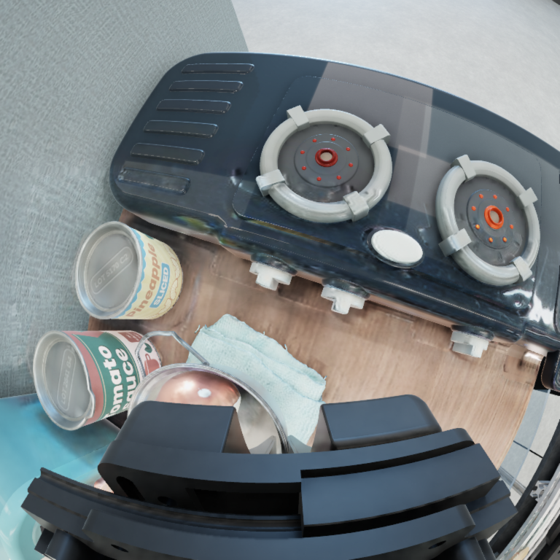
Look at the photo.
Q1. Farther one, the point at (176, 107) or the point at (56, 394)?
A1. the point at (176, 107)

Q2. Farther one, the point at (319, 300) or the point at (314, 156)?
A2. the point at (319, 300)

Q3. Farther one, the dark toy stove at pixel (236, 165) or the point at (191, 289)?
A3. the point at (191, 289)

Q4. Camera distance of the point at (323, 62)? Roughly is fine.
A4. approximately 7 in

